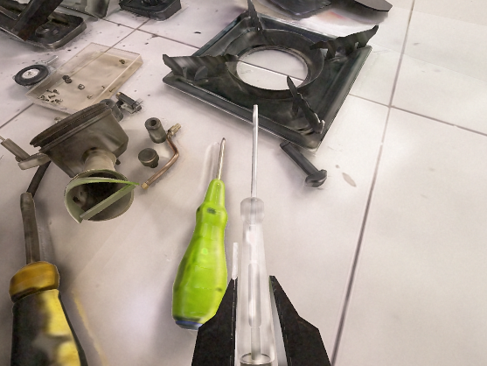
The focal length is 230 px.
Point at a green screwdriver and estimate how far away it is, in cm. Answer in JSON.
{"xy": [205, 264], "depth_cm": 16.7}
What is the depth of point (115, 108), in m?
0.268
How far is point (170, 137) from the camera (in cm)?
26.1
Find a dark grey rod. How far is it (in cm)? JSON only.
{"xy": [312, 179], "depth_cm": 22.1}
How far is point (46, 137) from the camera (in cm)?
18.2
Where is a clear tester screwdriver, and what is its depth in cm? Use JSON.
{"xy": [256, 335], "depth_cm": 8.9}
